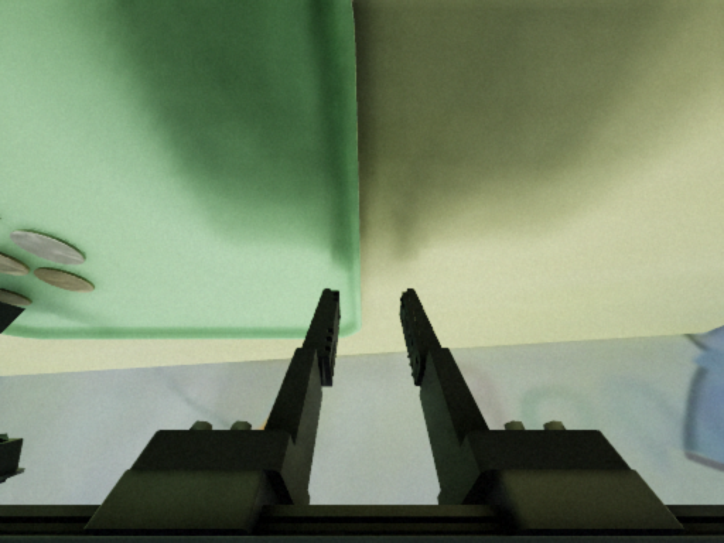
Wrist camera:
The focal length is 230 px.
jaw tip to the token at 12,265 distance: 18.8 cm.
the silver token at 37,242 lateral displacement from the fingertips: Left: 15.4 cm.
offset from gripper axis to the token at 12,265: Left: 18.6 cm; up: 1.0 cm.
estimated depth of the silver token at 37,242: 10.5 cm.
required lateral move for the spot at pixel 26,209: Left.
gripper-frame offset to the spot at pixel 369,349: Right: 0.5 cm; down: 13.0 cm; forward: 8.4 cm.
